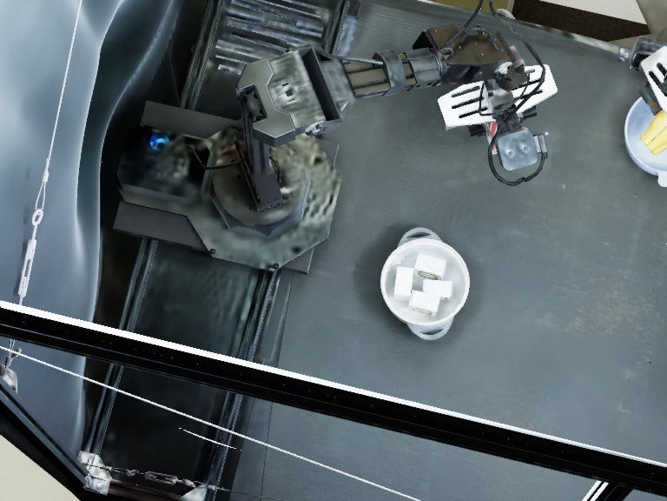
depth from camera for the white rectangular block at (416, 302)
A: 3.02 m
B: 1.74 m
C: 5.25 m
A
Next: depth of pixel (637, 87) minus depth of pixel (206, 376).
A: 0.72 m
B: 1.38 m
C: 5.03 m
D: 2.63 m
B
distance from pixel (206, 376) to the white rectangular block at (416, 302)?
A: 1.30 m
B: 0.91 m
A
I need to know which is nearer the camera, pixel (459, 258) or pixel (43, 175).
A: pixel (43, 175)
B: pixel (459, 258)
A
For this image, determine the depth of pixel (247, 72).
A: 2.63 m
B: 5.24 m
A
What's the z-distance of pixel (399, 271) from the camera?
A: 3.03 m
B: 0.91 m
C: 1.66 m
D: 5.54 m
A
How far does pixel (114, 21) lie from the point of view of this shot?
A: 2.79 m
B: 1.73 m
A
